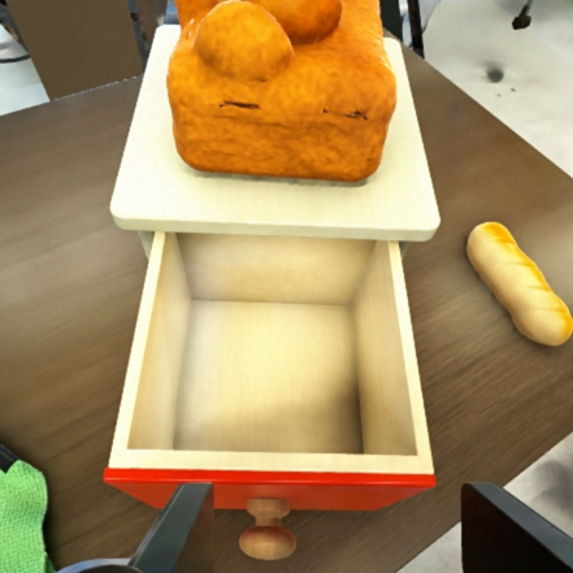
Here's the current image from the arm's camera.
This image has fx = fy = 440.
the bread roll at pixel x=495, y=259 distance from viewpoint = 307 mm
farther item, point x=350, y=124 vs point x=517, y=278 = point x=517, y=278
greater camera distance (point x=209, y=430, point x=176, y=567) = point x=209, y=430
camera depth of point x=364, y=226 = 195 mm
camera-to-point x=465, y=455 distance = 252 mm
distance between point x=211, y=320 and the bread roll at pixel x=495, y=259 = 199 mm
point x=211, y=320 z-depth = 270 mm
